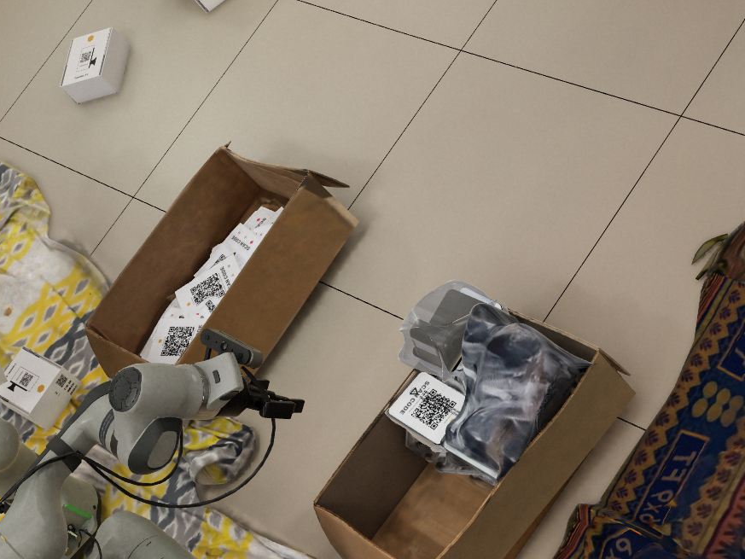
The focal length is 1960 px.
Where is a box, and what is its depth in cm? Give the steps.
Pixel: (87, 63)
Edge pixels: (86, 101), (104, 29)
Size in the image = √((104 - 86)² + (101 - 29)²) = 74 px
Physical size ≈ 17.8 cm
Depth = focal length · physical size / size in the image = 1960 · 17.8 / 74 = 471.5 cm
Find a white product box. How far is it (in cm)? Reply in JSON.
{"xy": [41, 381], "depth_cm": 409.8}
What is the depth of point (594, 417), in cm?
329.5
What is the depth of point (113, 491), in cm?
391.2
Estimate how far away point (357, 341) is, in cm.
379.6
